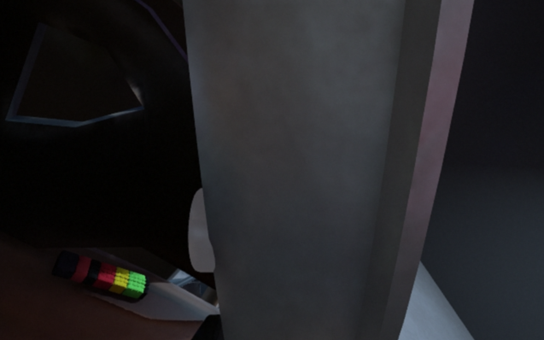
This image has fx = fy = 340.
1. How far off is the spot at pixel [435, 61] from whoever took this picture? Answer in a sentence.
It's about 3.4 centimetres away.
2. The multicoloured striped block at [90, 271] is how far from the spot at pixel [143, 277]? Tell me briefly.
Straight line: 4.9 centimetres.
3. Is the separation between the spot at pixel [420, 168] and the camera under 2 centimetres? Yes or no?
No.
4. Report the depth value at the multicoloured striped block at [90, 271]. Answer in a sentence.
I'd say 28.2 centimetres.
